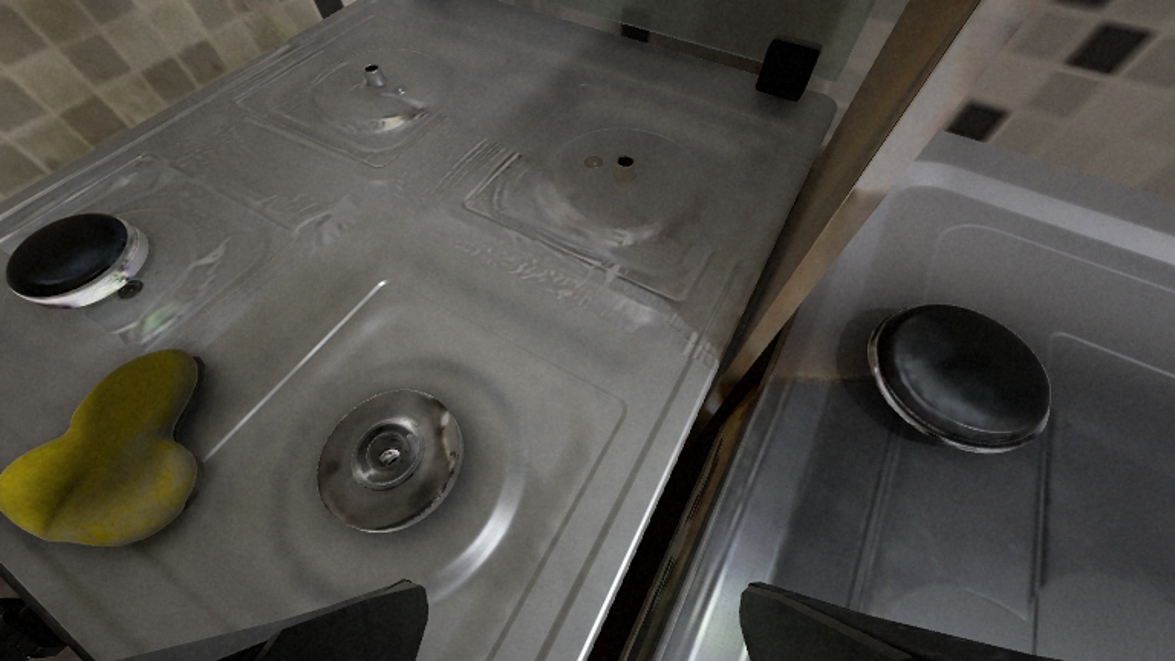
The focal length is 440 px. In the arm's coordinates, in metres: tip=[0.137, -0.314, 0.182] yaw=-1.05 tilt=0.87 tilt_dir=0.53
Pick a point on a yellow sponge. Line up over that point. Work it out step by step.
Yellow sponge: pixel (124, 430)
Going straight down, the gripper lands at: (583, 584)
Offset right in the image ≈ -0.233 m
Offset up in the image ≈ 0.066 m
Image right, in the arm's axes = (cos(yaw), sin(yaw)) = (cos(-1.05), sin(-1.05)) = (0.498, -0.867)
Image up, in the arm's axes = (-sin(yaw), cos(yaw)) = (0.867, 0.498)
Move = offset right · image right + offset up · image up = -0.233 · (0.498, -0.867) + 0.066 · (0.867, 0.498) = (-0.059, 0.235) m
Goal = tip + move = (0.137, -0.314) + (-0.059, 0.235) = (0.078, -0.079) m
Distance to move = √((-0.059)² + 0.235²) = 0.242 m
Lined up already (within 0.02 m)? 0.242 ≥ 0.02, so no
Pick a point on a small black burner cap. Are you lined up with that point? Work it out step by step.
Small black burner cap: pixel (42, 265)
Going straight down, the gripper lands at: (583, 584)
Offset right in the image ≈ -0.327 m
Offset up in the image ≈ 0.163 m
Image right, in the arm's axes = (cos(yaw), sin(yaw)) = (cos(-1.05), sin(-1.05)) = (0.498, -0.867)
Image up, in the arm's axes = (-sin(yaw), cos(yaw)) = (0.867, 0.498)
Move = offset right · image right + offset up · image up = -0.327 · (0.498, -0.867) + 0.163 · (0.867, 0.498) = (-0.022, 0.365) m
Goal = tip + move = (0.137, -0.314) + (-0.022, 0.365) = (0.115, 0.051) m
Distance to move = √((-0.022)² + 0.365²) = 0.366 m
Lined up (within 0.02 m)? 0.366 ≥ 0.02, so no
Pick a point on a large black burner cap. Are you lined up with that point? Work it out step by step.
Large black burner cap: pixel (952, 345)
Going straight down, the gripper lands at: (583, 584)
Offset right in the image ≈ 0.201 m
Offset up in the image ≈ 0.114 m
Image right, in the arm's axes = (cos(yaw), sin(yaw)) = (cos(-1.05), sin(-1.05)) = (0.498, -0.867)
Image up, in the arm's axes = (-sin(yaw), cos(yaw)) = (0.867, 0.498)
Move = offset right · image right + offset up · image up = 0.201 · (0.498, -0.867) + 0.114 · (0.867, 0.498) = (0.199, -0.117) m
Goal = tip + move = (0.137, -0.314) + (0.199, -0.117) = (0.336, -0.431) m
Distance to move = √(0.199² + (-0.117)²) = 0.231 m
Lined up (within 0.02 m)? 0.231 ≥ 0.02, so no
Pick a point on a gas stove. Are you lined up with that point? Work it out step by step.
Gas stove: pixel (439, 94)
Going straight down, the gripper lands at: (583, 584)
Offset right in the image ≈ -0.136 m
Offset up in the image ≈ 0.389 m
Image right, in the arm's axes = (cos(yaw), sin(yaw)) = (cos(-1.05), sin(-1.05)) = (0.498, -0.867)
Image up, in the arm's axes = (-sin(yaw), cos(yaw)) = (0.867, 0.498)
Move = offset right · image right + offset up · image up = -0.136 · (0.498, -0.867) + 0.389 · (0.867, 0.498) = (0.270, 0.312) m
Goal = tip + move = (0.137, -0.314) + (0.270, 0.312) = (0.407, -0.002) m
Distance to move = √(0.270² + 0.312²) = 0.413 m
Lined up (within 0.02 m)? 0.413 ≥ 0.02, so no
